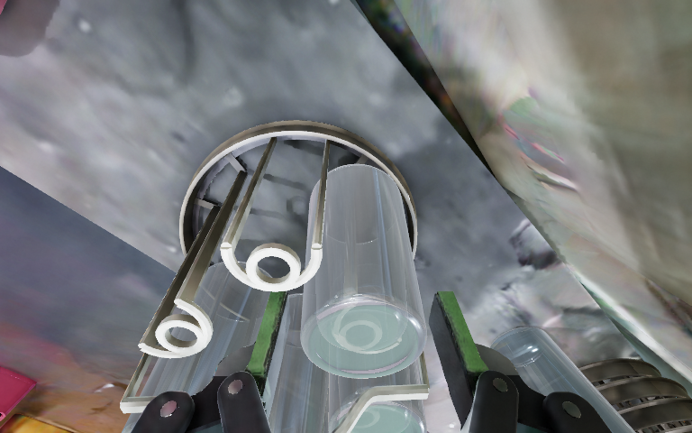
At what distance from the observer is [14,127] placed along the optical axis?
0.674 ft

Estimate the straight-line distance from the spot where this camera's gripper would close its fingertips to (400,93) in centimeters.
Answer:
15.7

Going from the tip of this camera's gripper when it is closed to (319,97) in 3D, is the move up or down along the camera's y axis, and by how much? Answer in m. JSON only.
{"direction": "up", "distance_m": 0.131}

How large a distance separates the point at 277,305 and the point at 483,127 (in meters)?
0.568

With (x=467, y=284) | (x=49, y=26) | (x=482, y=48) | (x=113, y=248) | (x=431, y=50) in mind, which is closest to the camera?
(x=49, y=26)

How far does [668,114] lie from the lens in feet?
0.669

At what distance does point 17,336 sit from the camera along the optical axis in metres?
0.929

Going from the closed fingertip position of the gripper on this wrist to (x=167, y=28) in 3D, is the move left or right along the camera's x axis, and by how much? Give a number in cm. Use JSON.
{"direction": "left", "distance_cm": 12.8}

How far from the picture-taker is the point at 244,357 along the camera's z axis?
0.337ft

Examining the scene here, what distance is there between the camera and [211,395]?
0.091 meters

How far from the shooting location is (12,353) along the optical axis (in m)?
0.963

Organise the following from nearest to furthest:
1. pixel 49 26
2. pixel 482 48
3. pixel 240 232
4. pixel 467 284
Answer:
pixel 240 232, pixel 49 26, pixel 467 284, pixel 482 48

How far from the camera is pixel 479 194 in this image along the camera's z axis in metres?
0.254

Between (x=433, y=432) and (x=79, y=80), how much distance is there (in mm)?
610

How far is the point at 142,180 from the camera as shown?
229mm

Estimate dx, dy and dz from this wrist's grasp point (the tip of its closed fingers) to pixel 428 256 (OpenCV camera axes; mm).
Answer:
(78, 1, 143)

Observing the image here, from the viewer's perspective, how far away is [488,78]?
40.1cm

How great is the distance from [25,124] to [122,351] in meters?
1.122

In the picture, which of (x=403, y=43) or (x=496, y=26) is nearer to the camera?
(x=496, y=26)

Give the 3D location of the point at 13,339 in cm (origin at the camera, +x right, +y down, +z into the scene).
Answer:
(-114.0, 42.2, 93.6)

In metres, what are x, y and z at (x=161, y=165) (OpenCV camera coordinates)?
(-0.152, -0.042, 0.224)

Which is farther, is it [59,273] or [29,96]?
[59,273]

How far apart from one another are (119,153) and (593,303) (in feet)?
1.694

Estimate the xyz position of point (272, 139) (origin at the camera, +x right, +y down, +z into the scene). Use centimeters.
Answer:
(-5.4, -5.7, 20.0)

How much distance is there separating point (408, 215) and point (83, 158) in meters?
0.272

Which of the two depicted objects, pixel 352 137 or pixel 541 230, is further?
pixel 541 230

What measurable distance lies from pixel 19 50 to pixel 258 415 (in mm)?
279
